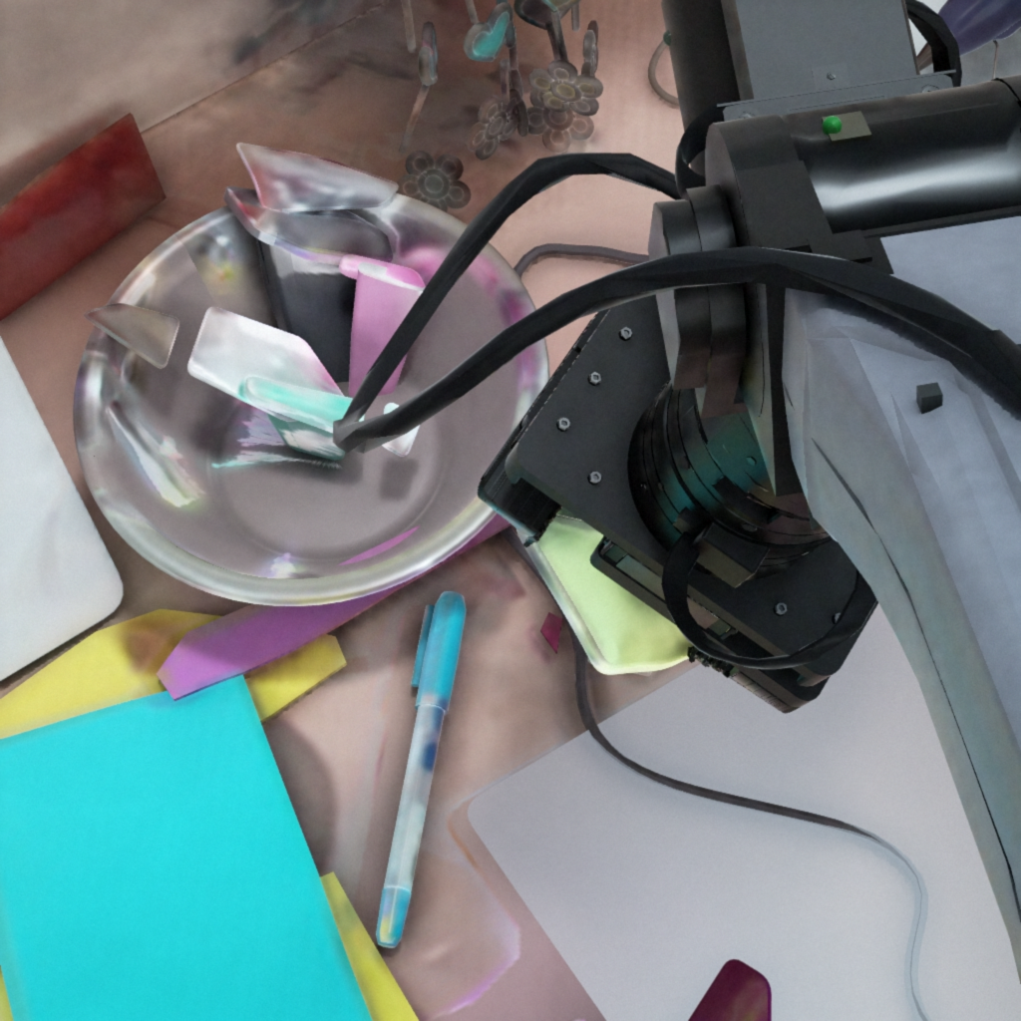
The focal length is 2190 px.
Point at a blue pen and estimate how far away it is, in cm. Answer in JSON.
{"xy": [447, 613], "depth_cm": 76.1}
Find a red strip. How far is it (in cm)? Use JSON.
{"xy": [111, 203], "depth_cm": 85.5}
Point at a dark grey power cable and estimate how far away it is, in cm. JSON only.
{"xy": [794, 813], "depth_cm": 72.3}
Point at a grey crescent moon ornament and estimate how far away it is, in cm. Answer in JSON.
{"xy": [552, 94], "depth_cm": 84.1}
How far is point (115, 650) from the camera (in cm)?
77.1
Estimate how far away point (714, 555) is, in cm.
53.6
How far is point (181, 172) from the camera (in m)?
0.879
